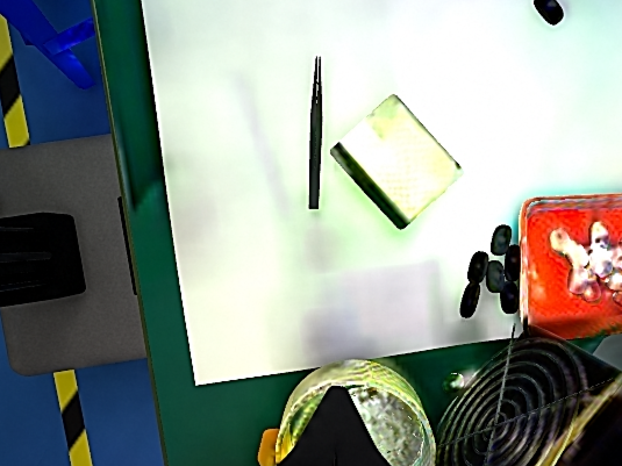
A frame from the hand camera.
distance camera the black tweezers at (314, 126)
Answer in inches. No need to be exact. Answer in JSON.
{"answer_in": 10}

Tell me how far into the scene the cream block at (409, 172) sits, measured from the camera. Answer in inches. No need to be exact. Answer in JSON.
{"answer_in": 10}

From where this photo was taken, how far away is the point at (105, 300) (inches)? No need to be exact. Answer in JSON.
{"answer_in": 34}

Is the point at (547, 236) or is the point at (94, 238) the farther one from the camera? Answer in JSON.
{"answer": "point at (94, 238)"}

